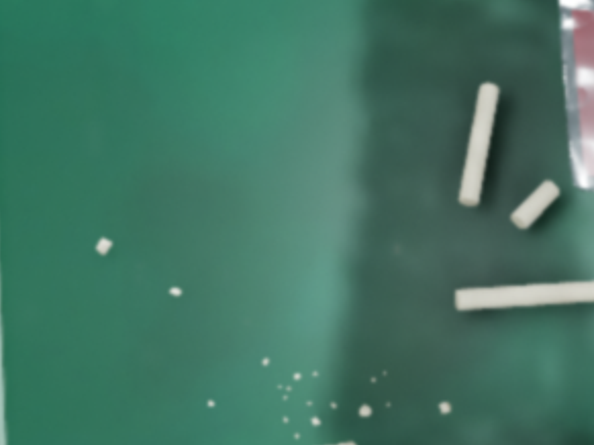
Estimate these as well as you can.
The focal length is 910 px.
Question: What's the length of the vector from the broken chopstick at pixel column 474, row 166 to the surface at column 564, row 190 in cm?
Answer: My estimate is 2.3 cm.

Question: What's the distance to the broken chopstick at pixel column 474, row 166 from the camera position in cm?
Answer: Its depth is about 20.7 cm.

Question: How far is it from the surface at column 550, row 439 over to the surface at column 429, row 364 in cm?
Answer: Around 3.0 cm.

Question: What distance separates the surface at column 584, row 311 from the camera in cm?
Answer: The camera is 20.2 cm from the surface at column 584, row 311.

